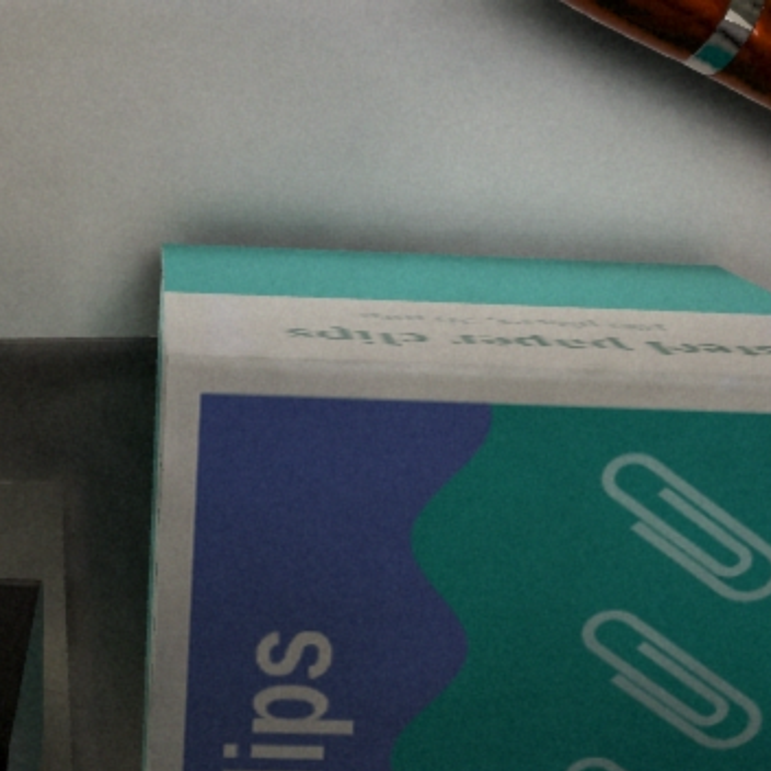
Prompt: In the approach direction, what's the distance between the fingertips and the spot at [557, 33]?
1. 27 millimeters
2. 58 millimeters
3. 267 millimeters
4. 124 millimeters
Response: 1. 27 millimeters

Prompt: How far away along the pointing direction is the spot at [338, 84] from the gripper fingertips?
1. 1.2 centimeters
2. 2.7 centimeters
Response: 2. 2.7 centimeters

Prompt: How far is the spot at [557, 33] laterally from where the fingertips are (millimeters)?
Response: right: 18 millimeters

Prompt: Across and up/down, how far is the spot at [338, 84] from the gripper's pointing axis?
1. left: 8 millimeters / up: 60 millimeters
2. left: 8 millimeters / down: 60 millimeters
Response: 1. left: 8 millimeters / up: 60 millimeters

